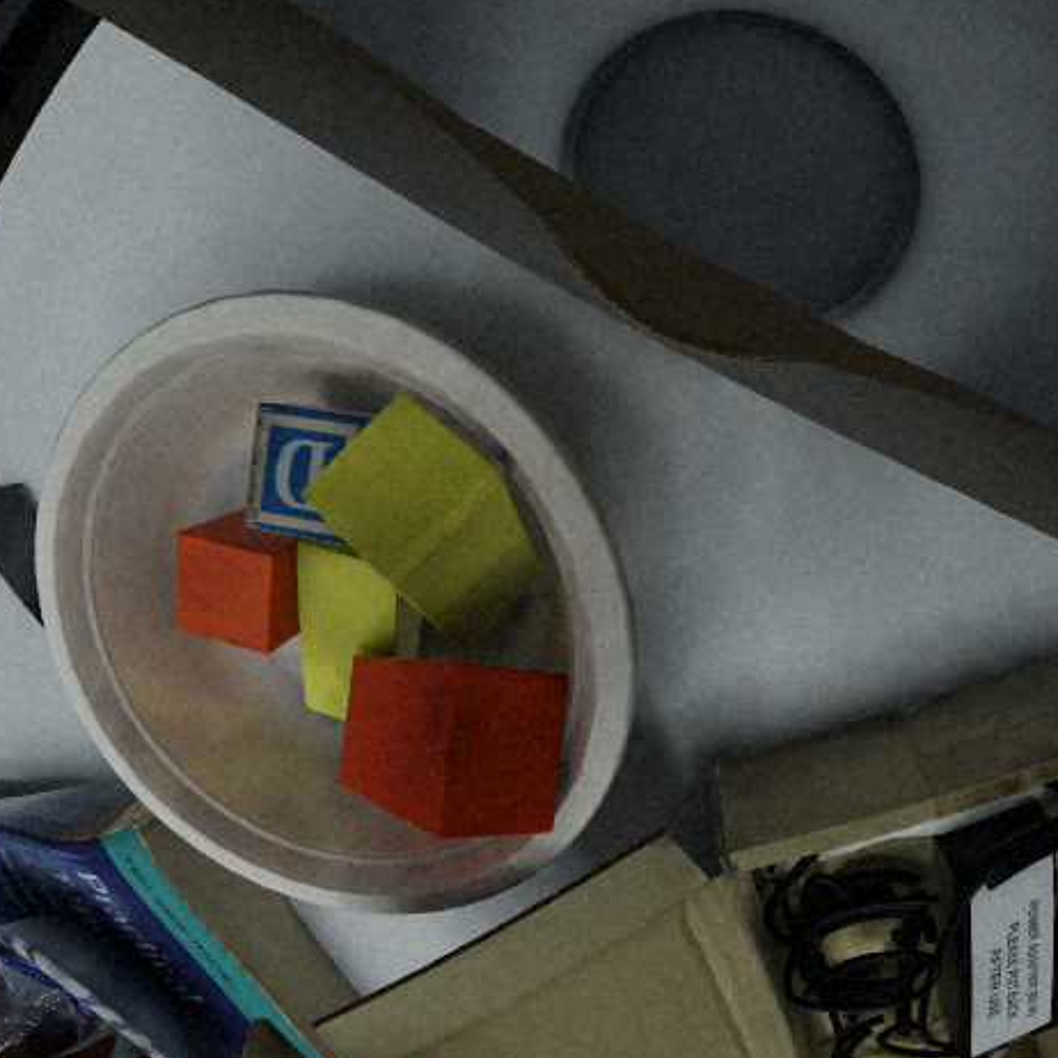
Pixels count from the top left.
Would the large red block near (470, 715) go between two walls 1.5 cm apart? Answer yes or no.
Answer:
No
the yellow block near (438, 502) broader than 4 cm
Answer yes or no.
Answer:
No
how far away is the yellow block near (438, 502) from the camera in this shot
Answer in cm.
Answer:
12.1 cm, roughly.
